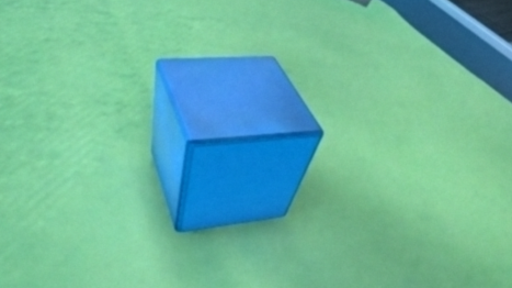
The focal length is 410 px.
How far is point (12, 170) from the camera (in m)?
0.100
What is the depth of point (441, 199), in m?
0.120
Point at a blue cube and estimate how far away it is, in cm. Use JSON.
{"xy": [258, 156], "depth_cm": 8.3}
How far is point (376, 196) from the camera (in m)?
0.116
